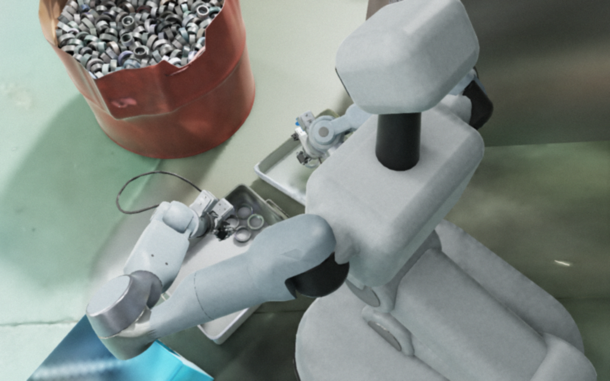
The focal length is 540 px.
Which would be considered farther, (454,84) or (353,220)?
(353,220)

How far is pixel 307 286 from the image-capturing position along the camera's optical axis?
84.4 centimetres

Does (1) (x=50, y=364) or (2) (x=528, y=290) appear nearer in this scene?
(1) (x=50, y=364)

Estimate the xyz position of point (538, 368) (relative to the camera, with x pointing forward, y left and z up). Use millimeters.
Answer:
(1065, -463, -353)

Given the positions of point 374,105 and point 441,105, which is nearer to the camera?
point 374,105

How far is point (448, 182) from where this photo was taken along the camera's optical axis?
34.52 inches

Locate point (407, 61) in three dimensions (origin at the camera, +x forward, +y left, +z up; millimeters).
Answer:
(633, -120, 153)

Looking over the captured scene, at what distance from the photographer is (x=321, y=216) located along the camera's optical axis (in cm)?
85.4

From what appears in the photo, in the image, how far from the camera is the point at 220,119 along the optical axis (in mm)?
1755

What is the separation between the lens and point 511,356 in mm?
1069

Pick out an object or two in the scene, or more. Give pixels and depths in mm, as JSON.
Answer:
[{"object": "large red bin", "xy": [151, 97], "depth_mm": 1484}]

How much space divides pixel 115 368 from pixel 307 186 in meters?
0.700

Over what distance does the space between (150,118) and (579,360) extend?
126.4 centimetres

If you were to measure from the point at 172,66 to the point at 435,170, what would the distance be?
849 mm

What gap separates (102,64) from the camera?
5.027ft

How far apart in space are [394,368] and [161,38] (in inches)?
43.48

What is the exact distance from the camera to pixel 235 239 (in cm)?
167.5

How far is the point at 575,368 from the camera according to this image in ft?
3.473
